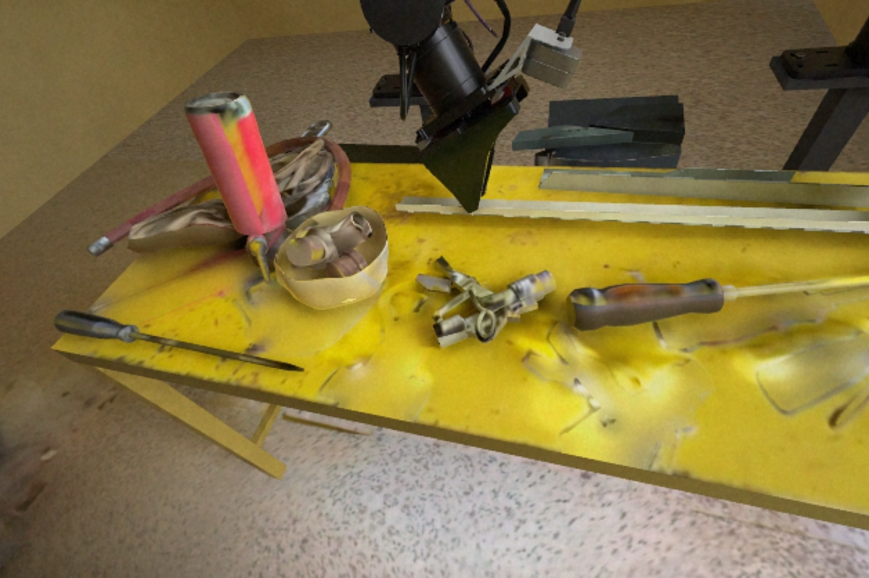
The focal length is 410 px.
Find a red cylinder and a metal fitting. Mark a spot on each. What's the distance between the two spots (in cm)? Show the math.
Red cylinder: at (259, 205), depth ≈ 43.1 cm
Metal fitting: at (530, 291), depth ≈ 37.5 cm
Gap in the image plane ≈ 29.0 cm
Depth gap = 43.1 − 37.5 = 5.6 cm
Total distance = √(gap in the image plane² + depth gap²) = √(29.0² + 5.6²) = 29.5 cm
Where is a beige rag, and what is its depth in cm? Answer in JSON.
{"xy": [193, 228], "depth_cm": 47.6}
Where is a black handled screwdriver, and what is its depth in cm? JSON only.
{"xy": [72, 324], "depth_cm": 44.1}
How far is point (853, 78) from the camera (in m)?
0.535
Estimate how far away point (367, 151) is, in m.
0.997
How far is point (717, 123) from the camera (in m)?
1.401
